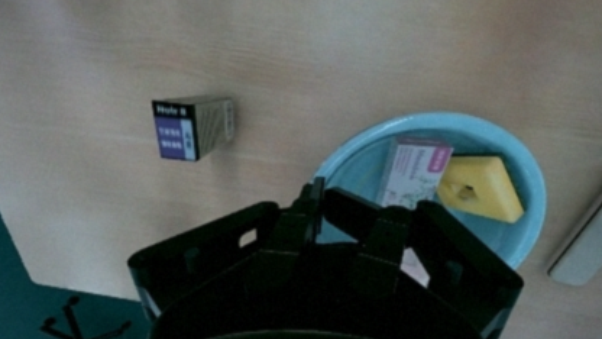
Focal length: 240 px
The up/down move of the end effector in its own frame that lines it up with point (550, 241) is 4.8 in down.
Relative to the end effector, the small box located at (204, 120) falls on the left.
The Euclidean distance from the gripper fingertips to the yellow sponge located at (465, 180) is 6.1 in.
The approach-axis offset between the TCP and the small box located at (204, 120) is 2.8 in.
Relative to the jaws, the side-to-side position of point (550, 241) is 11.6 in to the right.
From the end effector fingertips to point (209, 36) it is 8.9 in.
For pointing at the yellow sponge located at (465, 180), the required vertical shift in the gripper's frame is down.
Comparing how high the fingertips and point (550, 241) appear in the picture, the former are higher.
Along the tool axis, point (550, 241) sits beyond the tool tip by 5.2 in.
